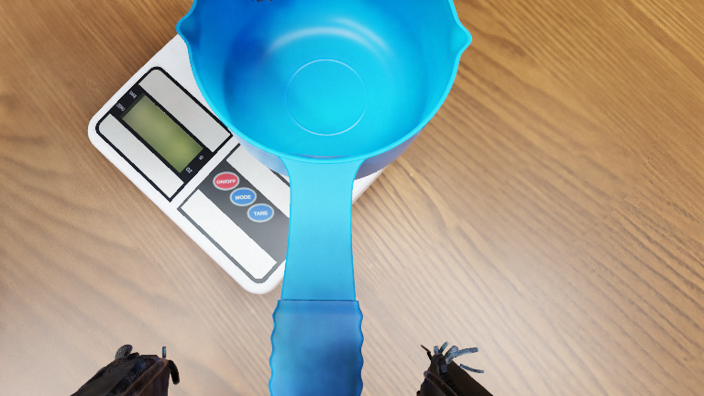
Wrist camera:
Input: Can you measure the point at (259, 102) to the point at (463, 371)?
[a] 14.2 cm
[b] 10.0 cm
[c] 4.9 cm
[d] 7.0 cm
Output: a
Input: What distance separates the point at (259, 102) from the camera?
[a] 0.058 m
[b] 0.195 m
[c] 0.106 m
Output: b
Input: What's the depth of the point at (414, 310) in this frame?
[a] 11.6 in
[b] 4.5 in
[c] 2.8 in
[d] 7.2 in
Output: a
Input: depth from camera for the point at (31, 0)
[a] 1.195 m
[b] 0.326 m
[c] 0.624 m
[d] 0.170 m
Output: b
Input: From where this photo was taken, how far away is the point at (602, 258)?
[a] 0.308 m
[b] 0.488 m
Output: a
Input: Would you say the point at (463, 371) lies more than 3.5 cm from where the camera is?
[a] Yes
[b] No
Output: a
